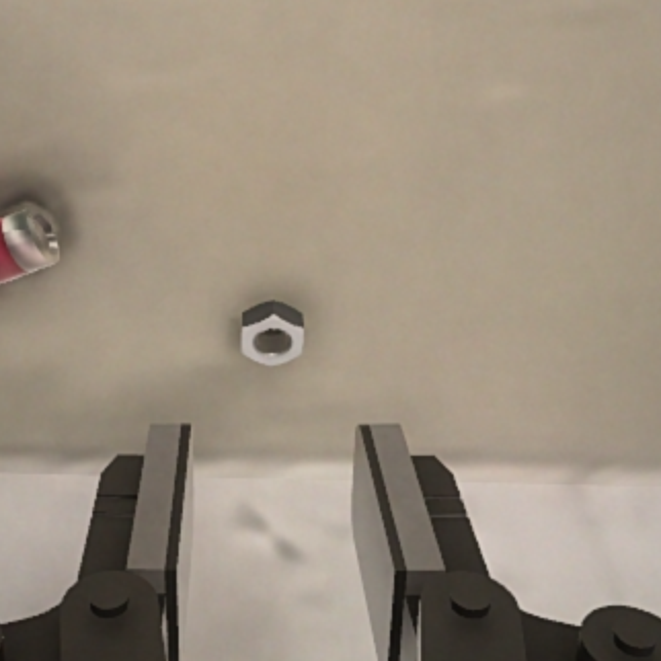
Q1. Jaw opening for the loose nut, in inches?
A1. 0.5

